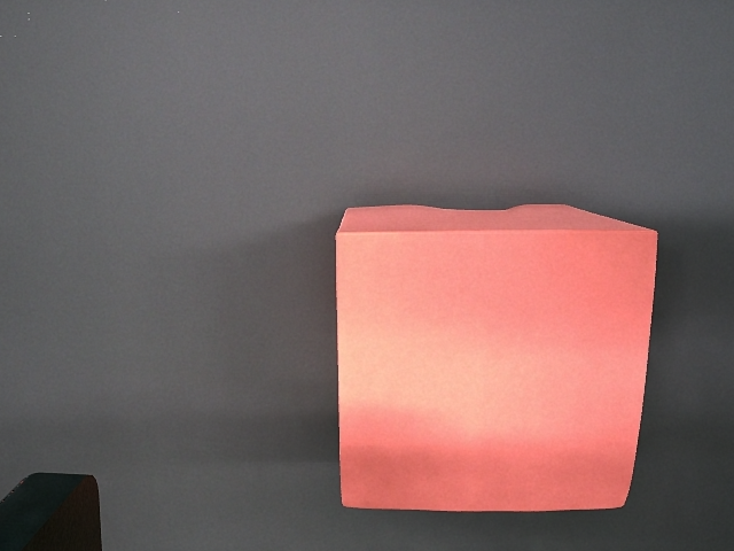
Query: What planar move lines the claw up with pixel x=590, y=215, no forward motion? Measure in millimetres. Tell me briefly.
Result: Approximately 42 millimeters right and 31 millimeters up.
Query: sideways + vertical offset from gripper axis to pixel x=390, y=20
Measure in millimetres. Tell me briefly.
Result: You'd move 6 millimeters left and 80 millimeters up.
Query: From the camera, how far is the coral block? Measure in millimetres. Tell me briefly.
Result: Estimated at 141 millimeters.
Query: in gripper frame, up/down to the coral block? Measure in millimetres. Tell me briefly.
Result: Roughly 11 millimeters up.
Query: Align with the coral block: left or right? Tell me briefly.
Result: Easy: right.
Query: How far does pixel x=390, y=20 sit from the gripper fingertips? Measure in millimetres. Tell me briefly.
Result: 135 millimeters away.
